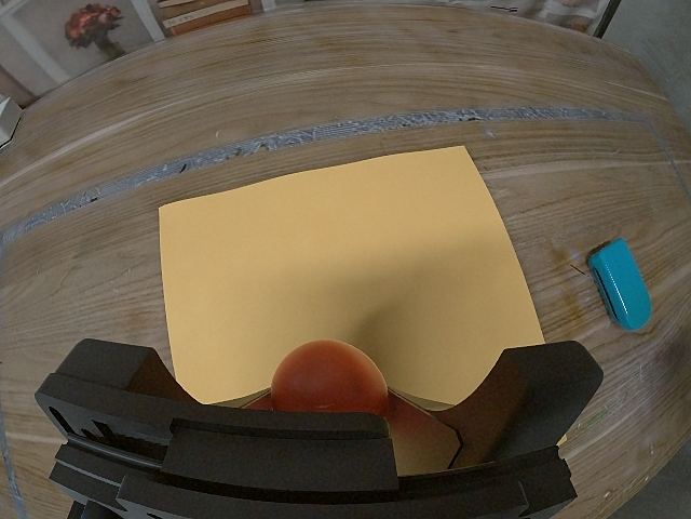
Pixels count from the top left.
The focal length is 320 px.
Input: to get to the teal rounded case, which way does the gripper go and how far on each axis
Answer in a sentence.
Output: The fingertips will meet the teal rounded case after a gripper-frame move of 279 millimetres to the right, 0 millimetres up and 73 millimetres forward.
